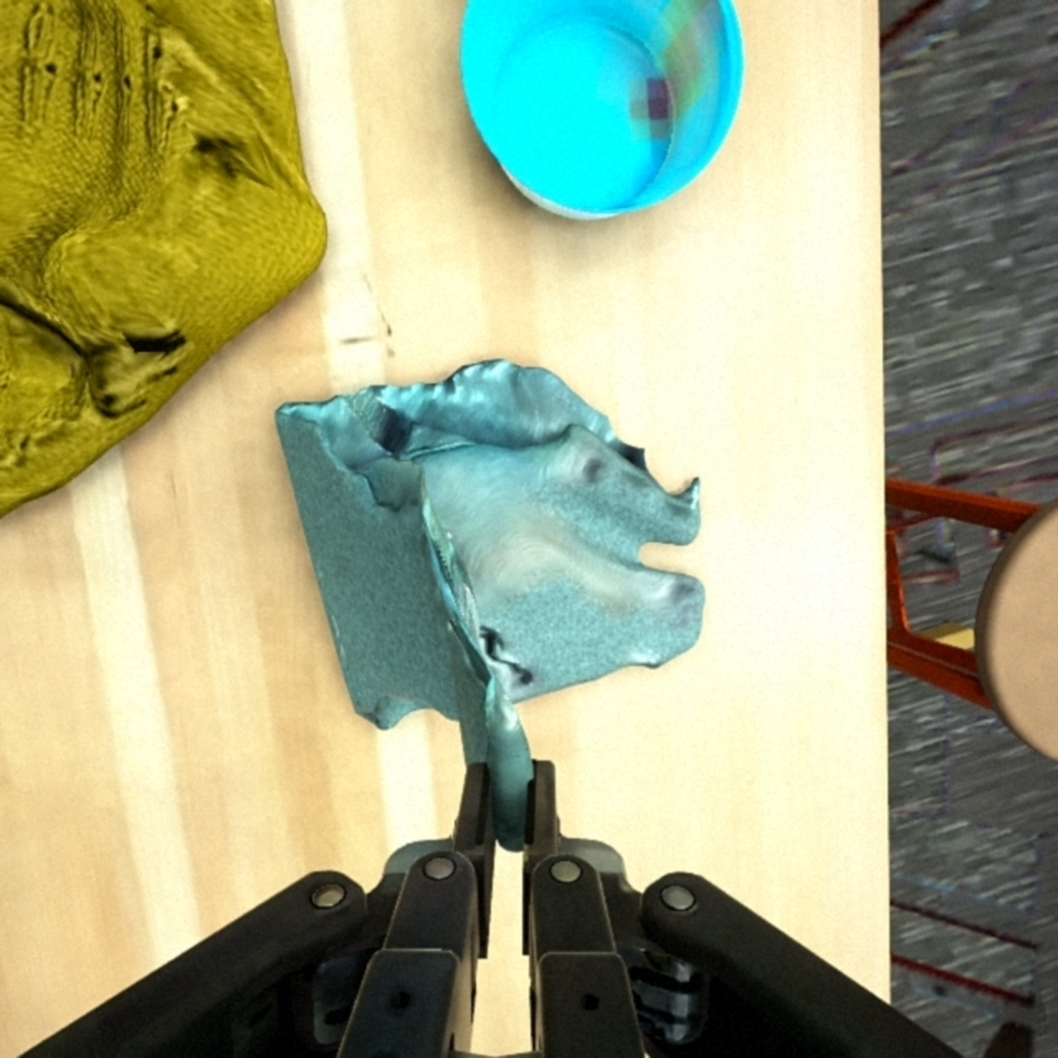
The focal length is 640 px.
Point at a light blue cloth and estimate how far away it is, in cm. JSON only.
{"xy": [430, 528], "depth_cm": 19.2}
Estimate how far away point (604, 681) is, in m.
0.351
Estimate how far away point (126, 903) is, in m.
0.343
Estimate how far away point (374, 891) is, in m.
0.113
